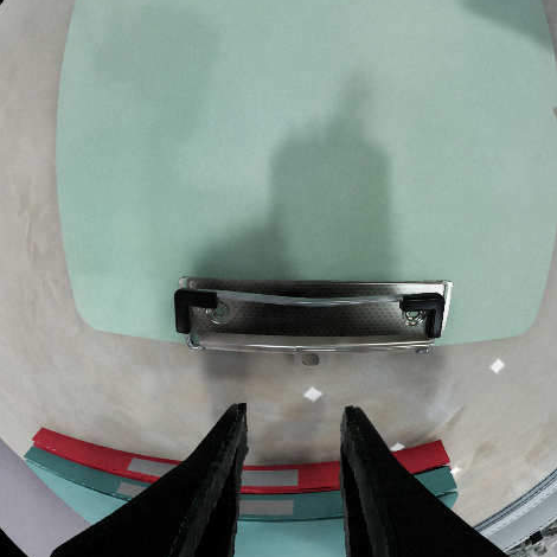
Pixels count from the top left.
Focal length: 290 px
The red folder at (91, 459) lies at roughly 15 centimetres from the camera.
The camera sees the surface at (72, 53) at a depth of 7 centimetres.
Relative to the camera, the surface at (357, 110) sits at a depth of 8 centimetres.
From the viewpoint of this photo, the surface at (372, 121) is 8 centimetres away.
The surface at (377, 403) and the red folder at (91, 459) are 19 centimetres apart.
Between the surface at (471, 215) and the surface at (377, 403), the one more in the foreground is the surface at (471, 215).
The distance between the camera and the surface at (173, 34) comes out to 7 centimetres.
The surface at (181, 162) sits 9 centimetres from the camera.
